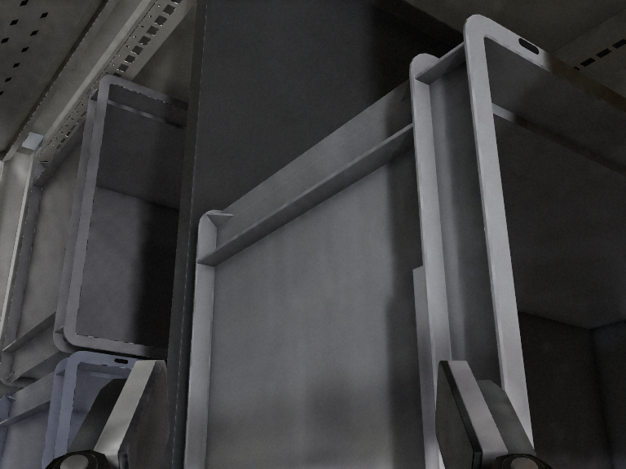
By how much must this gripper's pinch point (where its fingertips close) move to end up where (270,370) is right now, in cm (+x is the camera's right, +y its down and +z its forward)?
(-2.8, 5.7, 31.4)

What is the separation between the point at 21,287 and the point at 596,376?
877 mm

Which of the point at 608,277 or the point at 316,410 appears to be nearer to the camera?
the point at 316,410

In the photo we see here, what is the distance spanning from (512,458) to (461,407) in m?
0.021

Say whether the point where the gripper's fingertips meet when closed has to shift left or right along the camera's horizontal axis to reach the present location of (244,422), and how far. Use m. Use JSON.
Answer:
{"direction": "left", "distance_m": 0.046}

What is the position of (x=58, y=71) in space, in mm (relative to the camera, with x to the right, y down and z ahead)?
(-372, -239, 1036)

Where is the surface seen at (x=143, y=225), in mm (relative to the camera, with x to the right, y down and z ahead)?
(-318, -16, 1335)

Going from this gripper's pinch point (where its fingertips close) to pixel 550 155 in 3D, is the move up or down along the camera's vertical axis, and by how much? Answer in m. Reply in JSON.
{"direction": "up", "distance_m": 0.093}

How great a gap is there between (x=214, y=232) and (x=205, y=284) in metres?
0.049

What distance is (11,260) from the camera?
3.941 ft

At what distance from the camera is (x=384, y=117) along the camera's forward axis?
1.476 ft

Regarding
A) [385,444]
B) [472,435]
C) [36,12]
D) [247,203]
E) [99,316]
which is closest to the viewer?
[472,435]

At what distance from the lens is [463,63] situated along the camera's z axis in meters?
0.393

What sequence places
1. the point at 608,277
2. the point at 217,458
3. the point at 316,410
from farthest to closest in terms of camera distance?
1. the point at 608,277
2. the point at 217,458
3. the point at 316,410

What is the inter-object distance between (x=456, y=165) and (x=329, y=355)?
0.471 ft

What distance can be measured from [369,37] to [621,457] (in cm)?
59.0

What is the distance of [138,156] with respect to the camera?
1.201 m

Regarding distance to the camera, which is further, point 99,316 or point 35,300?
point 99,316

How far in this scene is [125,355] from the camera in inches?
37.07

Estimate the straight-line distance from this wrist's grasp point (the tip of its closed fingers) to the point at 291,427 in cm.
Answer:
29.2

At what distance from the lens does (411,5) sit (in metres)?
0.891

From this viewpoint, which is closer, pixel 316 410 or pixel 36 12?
pixel 316 410

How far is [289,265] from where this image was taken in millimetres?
503

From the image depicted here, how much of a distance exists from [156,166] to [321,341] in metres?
0.850

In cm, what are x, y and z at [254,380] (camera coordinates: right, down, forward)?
(-4.2, 10.4, 50.6)

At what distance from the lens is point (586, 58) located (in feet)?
3.257

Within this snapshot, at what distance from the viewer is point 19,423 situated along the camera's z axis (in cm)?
102.0
